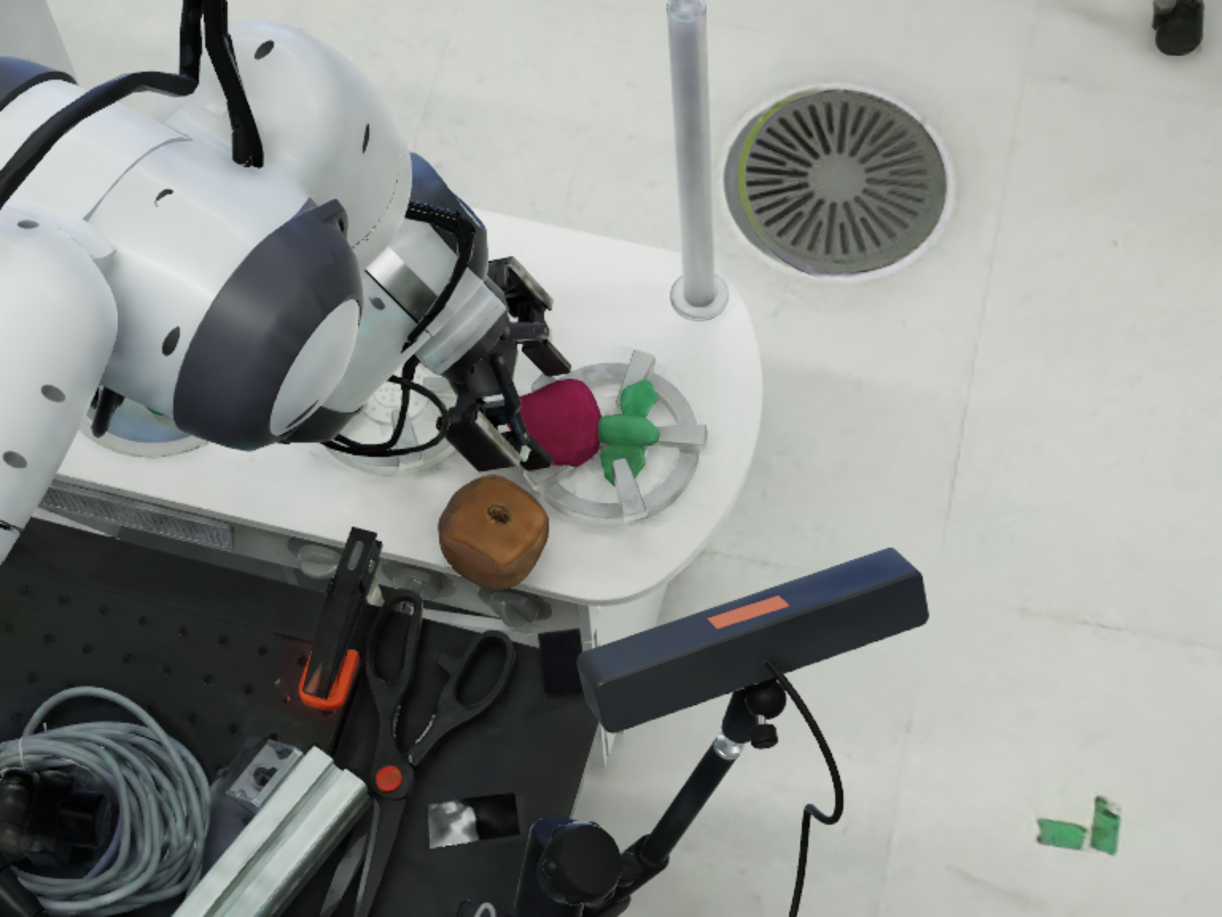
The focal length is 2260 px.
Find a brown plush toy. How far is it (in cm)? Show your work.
Position in the image: (502, 537)
Endpoints: (465, 577), (520, 486)
Span in pixels = sqrt((520 - 465)^2 + (577 - 486)^2) = 106 px
Actual span: about 7.7 cm
Depth = focal length * actual span / span in pixels = 2260 * 7.7 / 106 = 164.2 cm
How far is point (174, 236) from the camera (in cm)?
93.8
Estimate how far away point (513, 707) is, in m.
1.333
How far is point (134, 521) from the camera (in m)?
1.745
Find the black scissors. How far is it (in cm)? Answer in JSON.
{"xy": [382, 817], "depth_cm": 129.7}
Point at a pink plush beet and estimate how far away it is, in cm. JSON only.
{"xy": [576, 422], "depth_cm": 164.1}
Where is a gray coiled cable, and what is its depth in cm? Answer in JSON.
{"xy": [113, 890], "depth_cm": 125.3}
